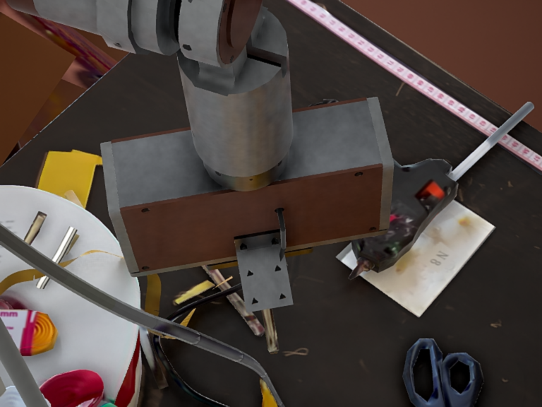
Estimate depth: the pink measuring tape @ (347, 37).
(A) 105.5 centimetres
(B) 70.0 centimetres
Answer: A
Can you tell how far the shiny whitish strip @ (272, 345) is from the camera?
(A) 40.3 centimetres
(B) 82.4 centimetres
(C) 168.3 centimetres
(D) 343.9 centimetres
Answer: B
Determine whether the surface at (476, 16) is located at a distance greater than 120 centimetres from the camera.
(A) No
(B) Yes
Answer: B
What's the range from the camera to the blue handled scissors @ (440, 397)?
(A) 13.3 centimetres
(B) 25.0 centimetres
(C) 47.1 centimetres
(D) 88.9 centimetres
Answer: D
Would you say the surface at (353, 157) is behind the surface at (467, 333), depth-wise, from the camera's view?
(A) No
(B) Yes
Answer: A
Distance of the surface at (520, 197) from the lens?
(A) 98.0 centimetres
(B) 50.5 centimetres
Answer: A
